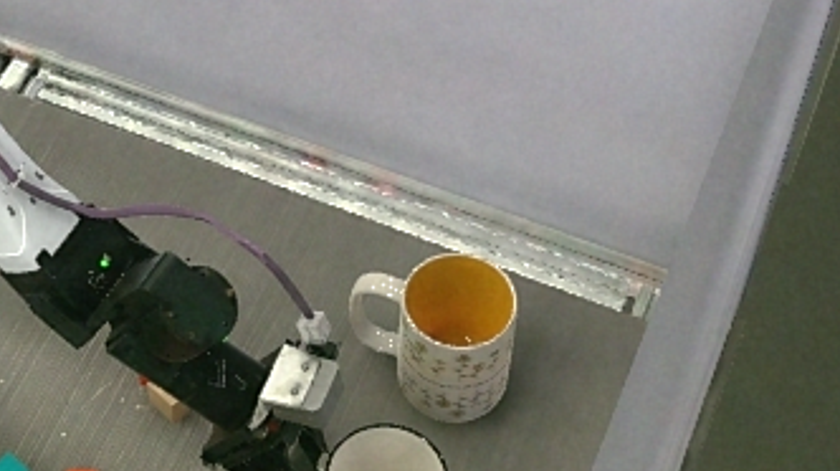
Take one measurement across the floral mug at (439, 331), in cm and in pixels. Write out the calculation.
True span ≈ 13.3 cm
Edge pixels: (421, 263), (463, 420)
Apparent span = √((463 - 421)² + (420 - 263)²) = 163 px
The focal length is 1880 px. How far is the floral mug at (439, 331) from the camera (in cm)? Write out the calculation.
Distance from the camera = focal length · true span / apparent span = 1880 · 13.3 / 163 = 153.4 cm
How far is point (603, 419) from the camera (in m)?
1.49
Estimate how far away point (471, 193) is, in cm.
169.4
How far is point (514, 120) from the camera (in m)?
1.59
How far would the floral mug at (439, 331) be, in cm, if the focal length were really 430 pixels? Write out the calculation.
Distance from the camera = focal length · true span / apparent span = 430 · 13.3 / 163 = 35.1 cm
